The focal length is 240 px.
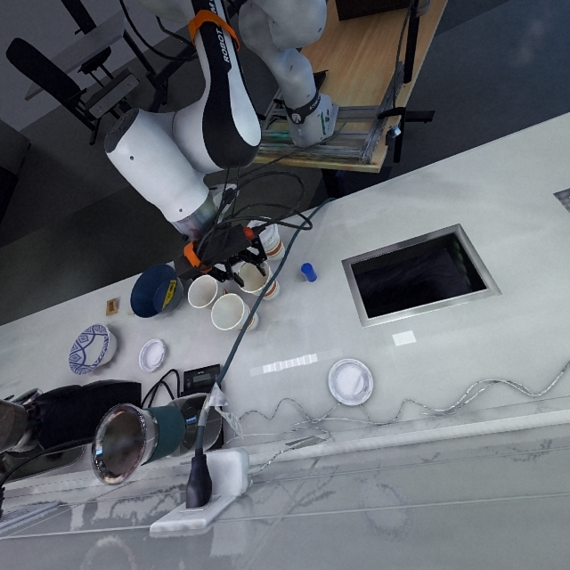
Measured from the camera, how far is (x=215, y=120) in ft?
1.030

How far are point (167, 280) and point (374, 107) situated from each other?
0.977 m

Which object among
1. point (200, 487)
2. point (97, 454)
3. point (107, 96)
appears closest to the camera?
point (200, 487)

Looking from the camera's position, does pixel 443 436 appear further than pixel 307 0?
No

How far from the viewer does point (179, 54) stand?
34.16 inches

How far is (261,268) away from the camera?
541 millimetres

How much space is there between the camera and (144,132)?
11.99 inches

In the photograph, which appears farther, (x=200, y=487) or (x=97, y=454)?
(x=97, y=454)

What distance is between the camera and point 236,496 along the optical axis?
11.65 inches

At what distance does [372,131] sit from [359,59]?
1.655 ft

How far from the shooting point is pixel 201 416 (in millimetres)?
327

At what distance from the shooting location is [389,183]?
67.4 centimetres

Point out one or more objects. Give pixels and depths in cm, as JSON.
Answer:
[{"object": "coffee carafe", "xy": [172, 435], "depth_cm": 44.0}, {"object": "white bowl", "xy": [109, 347], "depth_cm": 74.3}, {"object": "patterned paper bowl", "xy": [85, 362], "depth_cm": 76.0}, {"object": "dark blue bowl", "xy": [142, 304], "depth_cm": 77.0}, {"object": "paper cup", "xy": [224, 317], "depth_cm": 61.5}, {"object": "loose white lid", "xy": [354, 374], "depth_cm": 53.2}]

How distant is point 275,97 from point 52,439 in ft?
4.593

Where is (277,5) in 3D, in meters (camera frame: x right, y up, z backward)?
(-0.018, 0.648, -0.553)

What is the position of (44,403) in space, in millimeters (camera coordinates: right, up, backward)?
(-516, -254, -512)

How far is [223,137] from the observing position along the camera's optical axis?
1.063ft

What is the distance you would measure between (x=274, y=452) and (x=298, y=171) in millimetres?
2033
